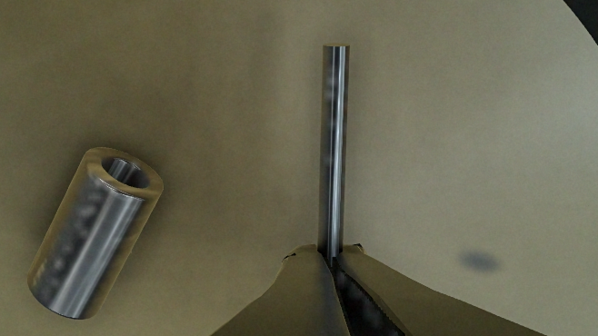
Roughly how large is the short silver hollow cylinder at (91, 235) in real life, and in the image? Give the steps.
Physical size: about 2.7 cm
Endpoints: (53, 312), (131, 156)
Size in the image = sqrt((131 - 53)^2 + (312 - 156)^2) = 174 px
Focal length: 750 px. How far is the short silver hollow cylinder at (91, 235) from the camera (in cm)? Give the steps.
Depth = focal length * physical size / size in the image = 750 * 2.7 / 174 = 11.6 cm
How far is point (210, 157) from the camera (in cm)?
12.1
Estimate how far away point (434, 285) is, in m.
0.130
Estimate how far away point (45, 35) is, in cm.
11.4
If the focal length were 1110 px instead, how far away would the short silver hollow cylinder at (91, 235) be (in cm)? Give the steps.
Depth = focal length * physical size / size in the image = 1110 * 2.7 / 174 = 17.2 cm
